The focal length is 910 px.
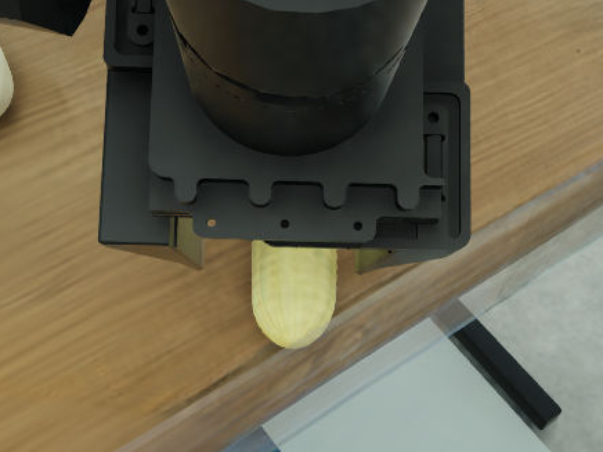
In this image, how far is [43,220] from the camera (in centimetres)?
36.6

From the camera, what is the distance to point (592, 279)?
46.20 inches

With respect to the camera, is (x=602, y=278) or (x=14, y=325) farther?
(x=602, y=278)

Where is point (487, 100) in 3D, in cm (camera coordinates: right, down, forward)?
(8.7, -5.9, 41.9)

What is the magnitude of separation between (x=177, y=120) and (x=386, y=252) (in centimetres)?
7.6

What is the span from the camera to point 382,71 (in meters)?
0.195

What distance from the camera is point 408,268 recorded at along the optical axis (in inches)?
14.18

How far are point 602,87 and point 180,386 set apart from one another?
246 mm

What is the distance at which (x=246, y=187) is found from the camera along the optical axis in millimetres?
248

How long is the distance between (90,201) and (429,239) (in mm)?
168

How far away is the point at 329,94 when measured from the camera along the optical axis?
191 mm

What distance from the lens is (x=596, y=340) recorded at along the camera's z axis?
1.119 meters

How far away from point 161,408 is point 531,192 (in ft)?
0.593

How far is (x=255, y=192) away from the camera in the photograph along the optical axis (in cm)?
24.2

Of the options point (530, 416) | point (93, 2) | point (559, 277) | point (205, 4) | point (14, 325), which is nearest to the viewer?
point (205, 4)

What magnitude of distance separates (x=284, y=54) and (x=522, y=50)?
30.5cm

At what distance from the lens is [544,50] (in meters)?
0.442

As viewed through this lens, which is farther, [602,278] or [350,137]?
[602,278]

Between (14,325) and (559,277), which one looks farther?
(559,277)

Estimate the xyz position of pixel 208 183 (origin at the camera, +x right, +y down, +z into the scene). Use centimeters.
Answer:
(-2.6, -1.2, 24.8)

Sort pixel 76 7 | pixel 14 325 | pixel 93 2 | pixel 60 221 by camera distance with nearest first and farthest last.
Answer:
pixel 76 7 < pixel 14 325 < pixel 60 221 < pixel 93 2

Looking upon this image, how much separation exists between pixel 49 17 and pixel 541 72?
0.312 meters

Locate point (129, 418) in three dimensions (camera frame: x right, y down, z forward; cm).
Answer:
(-6.0, 6.7, 31.7)
